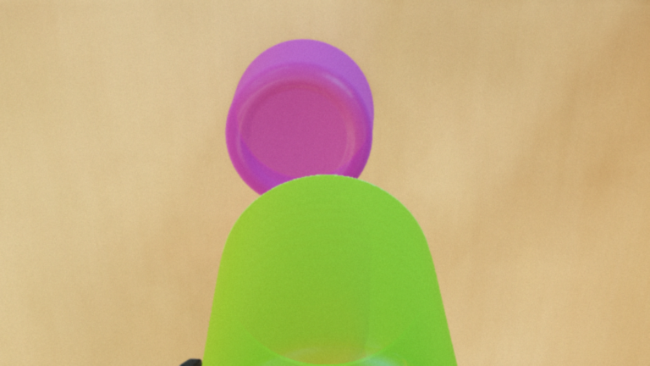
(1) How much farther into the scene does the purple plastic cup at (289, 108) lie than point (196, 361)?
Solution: 6.1 centimeters
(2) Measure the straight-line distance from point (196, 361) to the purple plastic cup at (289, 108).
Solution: 9.3 centimeters
